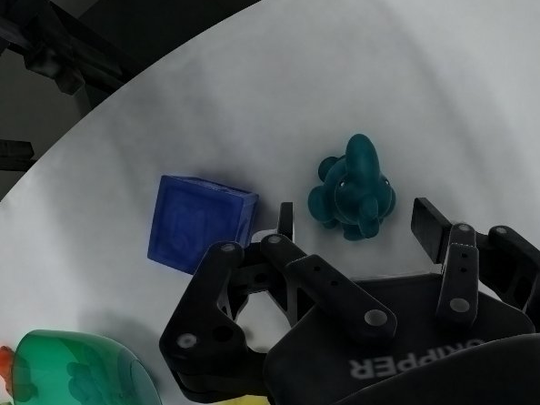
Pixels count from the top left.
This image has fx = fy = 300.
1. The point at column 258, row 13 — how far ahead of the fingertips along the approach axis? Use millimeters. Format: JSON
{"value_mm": 100}
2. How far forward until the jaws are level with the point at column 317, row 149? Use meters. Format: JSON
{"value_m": 0.057}
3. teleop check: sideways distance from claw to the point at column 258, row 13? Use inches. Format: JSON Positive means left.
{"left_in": 2.5}
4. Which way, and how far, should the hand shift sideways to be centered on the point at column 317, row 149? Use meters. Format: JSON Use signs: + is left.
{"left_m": 0.017}
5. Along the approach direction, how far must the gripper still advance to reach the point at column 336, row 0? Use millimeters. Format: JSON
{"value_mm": 102}
